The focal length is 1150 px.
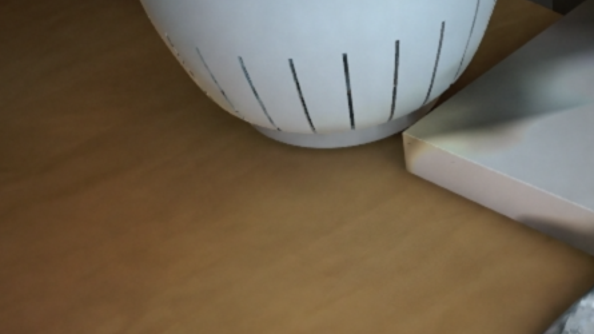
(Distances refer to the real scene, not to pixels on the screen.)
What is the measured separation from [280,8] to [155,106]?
0.659ft

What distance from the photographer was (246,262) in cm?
60.8

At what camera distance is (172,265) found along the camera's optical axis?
0.614m

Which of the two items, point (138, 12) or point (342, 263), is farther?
point (138, 12)

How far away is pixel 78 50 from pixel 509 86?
32.7 centimetres

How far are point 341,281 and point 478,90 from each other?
0.151m

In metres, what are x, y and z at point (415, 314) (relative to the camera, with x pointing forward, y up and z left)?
(0.558, -0.072, -0.058)

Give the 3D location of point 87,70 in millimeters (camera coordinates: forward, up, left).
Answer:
(798, 67, 146)

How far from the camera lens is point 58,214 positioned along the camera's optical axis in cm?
66.6

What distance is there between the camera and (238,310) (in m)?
0.578

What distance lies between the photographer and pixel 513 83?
65.9 cm

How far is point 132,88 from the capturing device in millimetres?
769

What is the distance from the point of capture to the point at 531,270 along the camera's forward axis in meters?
0.572

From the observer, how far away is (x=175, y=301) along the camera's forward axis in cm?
59.1

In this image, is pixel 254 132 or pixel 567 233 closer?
pixel 567 233

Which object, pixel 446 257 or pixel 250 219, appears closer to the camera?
pixel 446 257

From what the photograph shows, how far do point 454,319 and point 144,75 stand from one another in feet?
1.055
